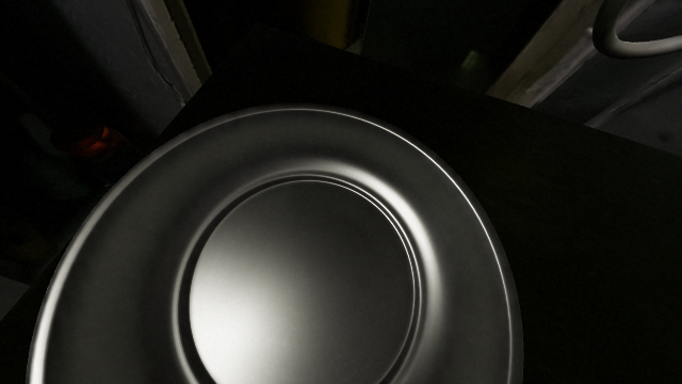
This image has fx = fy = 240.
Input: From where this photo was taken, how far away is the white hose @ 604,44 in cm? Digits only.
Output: 25.8
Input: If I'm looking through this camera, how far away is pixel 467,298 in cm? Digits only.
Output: 10.5
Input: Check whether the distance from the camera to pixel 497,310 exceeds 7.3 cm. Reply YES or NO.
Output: YES
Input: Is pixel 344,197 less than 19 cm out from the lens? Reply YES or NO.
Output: YES
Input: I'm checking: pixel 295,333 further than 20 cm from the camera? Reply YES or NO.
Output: NO
